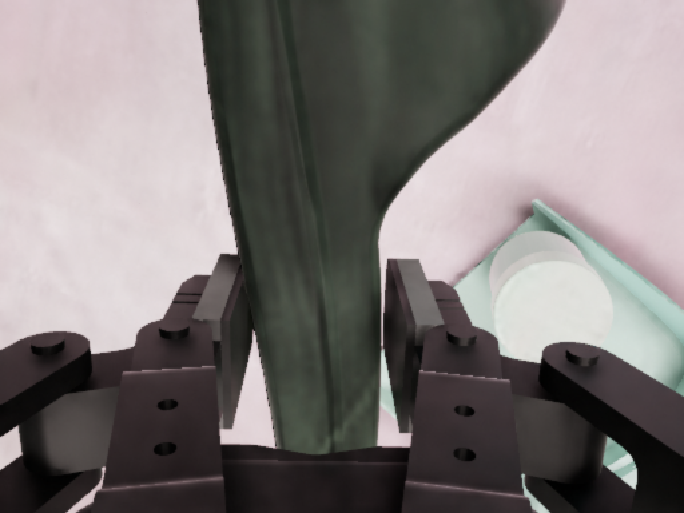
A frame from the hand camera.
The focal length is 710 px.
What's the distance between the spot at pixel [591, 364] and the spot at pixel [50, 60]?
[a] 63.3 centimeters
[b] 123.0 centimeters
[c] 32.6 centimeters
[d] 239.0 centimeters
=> c
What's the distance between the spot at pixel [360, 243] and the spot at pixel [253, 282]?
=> 2.3 centimeters
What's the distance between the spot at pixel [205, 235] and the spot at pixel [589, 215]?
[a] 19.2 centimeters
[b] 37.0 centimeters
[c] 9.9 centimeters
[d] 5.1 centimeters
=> a
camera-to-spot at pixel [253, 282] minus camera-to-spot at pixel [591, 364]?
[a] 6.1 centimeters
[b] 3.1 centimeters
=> b
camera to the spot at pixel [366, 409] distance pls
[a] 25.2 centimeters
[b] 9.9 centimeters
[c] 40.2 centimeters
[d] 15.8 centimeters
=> d
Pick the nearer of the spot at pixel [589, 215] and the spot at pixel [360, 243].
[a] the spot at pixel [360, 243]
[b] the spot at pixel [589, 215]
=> a
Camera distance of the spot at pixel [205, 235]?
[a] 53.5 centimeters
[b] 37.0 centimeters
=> b
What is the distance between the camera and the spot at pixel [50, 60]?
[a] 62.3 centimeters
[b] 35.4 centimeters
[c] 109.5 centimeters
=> b
